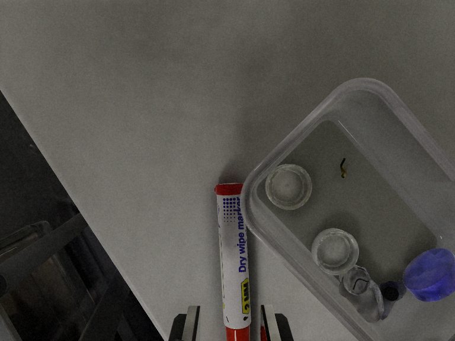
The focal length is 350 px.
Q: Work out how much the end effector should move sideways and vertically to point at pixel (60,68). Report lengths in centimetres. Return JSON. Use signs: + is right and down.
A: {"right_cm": -11.1, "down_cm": -14.5}
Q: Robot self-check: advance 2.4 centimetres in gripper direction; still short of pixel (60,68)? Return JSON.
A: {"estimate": true}
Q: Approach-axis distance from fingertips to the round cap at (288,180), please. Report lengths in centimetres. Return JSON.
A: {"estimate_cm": 6.0}
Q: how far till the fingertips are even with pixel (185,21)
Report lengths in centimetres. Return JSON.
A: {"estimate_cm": 6.2}
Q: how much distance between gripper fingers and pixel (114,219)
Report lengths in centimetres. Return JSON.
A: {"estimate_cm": 10.2}
